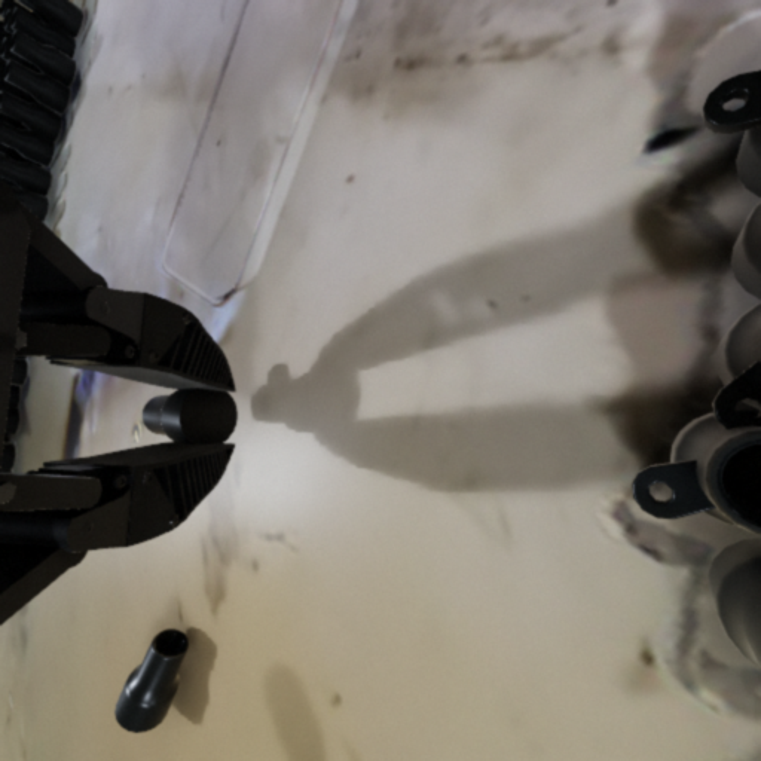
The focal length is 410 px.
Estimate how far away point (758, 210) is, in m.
0.091
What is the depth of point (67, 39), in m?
0.375
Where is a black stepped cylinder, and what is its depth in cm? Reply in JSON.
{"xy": [217, 424], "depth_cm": 17.5}
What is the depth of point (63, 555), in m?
0.096
